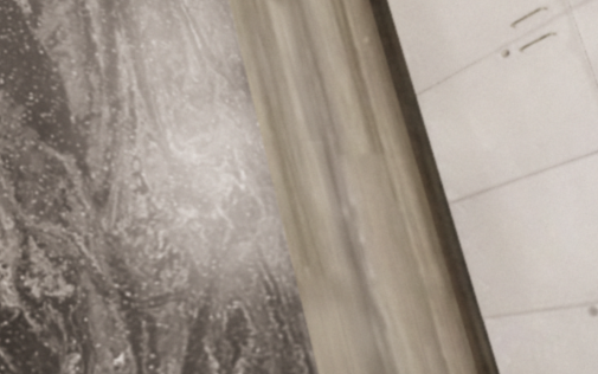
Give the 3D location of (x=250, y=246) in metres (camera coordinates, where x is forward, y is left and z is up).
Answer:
(0.401, 0.034, -0.042)

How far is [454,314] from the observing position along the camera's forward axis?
6.635 feet

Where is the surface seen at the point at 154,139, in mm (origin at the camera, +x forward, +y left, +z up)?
(379, 96, 32)

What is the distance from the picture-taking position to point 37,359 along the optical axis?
29.5 centimetres

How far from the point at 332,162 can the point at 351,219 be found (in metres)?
0.193

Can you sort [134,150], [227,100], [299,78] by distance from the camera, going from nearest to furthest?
[134,150]
[227,100]
[299,78]

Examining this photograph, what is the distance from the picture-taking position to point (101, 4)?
385 mm

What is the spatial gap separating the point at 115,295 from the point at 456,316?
1.856 metres

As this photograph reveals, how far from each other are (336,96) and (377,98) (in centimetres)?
20.0

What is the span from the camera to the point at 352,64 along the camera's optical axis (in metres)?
2.091

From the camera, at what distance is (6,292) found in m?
0.296

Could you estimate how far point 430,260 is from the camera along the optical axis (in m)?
2.030

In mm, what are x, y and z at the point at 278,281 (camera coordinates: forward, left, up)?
(407, 14, -67)

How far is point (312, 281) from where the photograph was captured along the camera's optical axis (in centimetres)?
168.4

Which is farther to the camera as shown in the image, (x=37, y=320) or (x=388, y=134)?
(x=388, y=134)

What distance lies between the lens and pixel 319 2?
2081 mm

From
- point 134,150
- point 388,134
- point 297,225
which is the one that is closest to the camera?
point 134,150

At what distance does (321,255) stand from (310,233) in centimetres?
7.1

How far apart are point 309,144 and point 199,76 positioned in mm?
1430

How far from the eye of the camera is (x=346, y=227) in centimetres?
183.2

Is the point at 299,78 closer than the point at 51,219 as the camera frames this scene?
No
